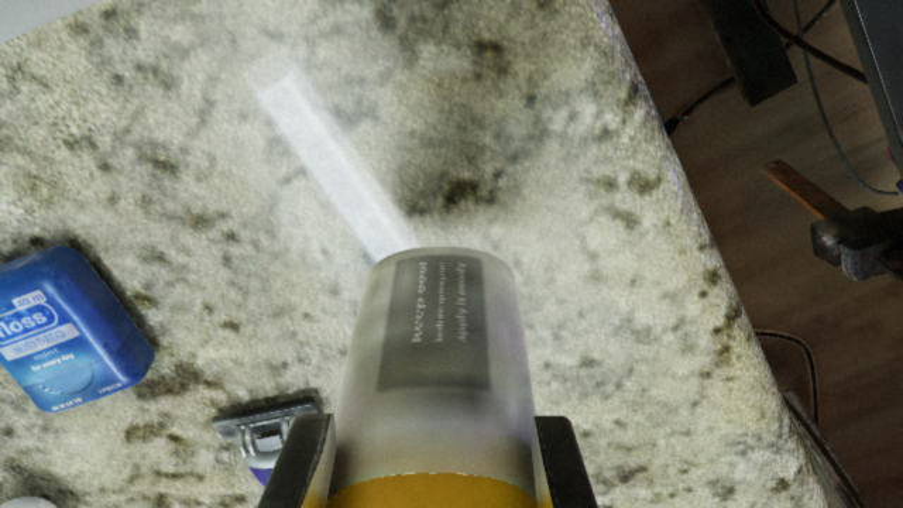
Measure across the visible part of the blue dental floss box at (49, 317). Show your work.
Actual size ≈ 5.2 cm
Edge pixels: (9, 262), (105, 396)
Apparent size = √((105 − 9)² + (396 − 262)²) = 165 px
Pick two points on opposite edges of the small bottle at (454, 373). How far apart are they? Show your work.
Actual size ≈ 4.0 cm
Edge pixels: (344, 372), (530, 374)
Apparent size = √((530 − 344)² + (374 − 372)²) = 186 px
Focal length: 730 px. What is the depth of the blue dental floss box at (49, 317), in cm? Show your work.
Depth = focal length × actual size ÷ apparent size = 730 × 5.2 ÷ 165 = 23.0 cm
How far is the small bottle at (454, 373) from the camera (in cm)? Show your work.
Depth = focal length × actual size ÷ apparent size = 730 × 4.0 ÷ 186 = 15.7 cm
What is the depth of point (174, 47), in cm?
20.4
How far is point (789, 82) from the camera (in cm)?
99.6
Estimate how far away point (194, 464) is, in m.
0.282
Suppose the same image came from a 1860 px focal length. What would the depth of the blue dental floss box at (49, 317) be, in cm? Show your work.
Depth = focal length × actual size ÷ apparent size = 1860 × 5.2 ÷ 165 = 58.6 cm
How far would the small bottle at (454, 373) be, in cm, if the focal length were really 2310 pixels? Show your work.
Depth = focal length × actual size ÷ apparent size = 2310 × 4.0 ÷ 186 = 49.7 cm
